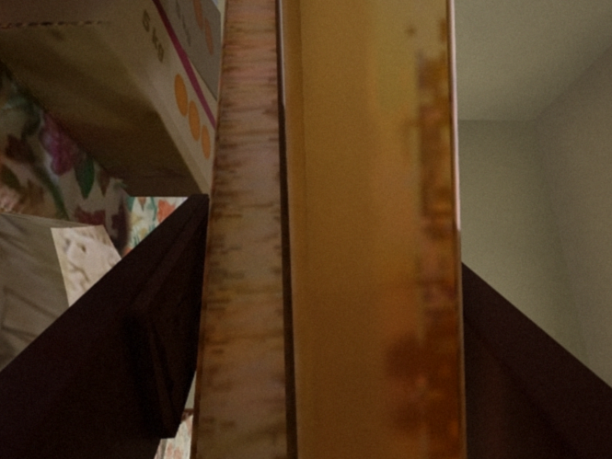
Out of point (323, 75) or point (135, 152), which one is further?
point (135, 152)

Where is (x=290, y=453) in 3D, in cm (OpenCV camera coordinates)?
(-0.2, 3.1, 4.6)

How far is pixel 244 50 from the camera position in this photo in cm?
7.7

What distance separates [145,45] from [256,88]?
523mm

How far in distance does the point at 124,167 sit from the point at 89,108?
170 mm

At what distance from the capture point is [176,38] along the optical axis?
569mm

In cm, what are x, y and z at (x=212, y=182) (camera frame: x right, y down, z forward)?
(-1.8, -0.9, 6.3)

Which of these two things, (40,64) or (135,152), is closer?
(40,64)

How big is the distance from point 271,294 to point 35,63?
62.8 cm

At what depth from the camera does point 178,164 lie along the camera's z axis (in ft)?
2.250

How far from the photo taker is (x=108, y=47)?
44.7 centimetres

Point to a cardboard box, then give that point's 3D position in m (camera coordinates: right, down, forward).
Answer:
(105, 72), at (-0.301, -0.236, 0.483)

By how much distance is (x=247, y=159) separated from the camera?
0.212ft

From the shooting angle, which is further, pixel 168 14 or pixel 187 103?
pixel 187 103

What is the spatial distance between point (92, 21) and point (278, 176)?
20.61 inches

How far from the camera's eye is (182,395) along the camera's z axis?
1.85 inches

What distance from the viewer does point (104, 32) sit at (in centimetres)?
42.8

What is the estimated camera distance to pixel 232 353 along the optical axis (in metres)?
0.050
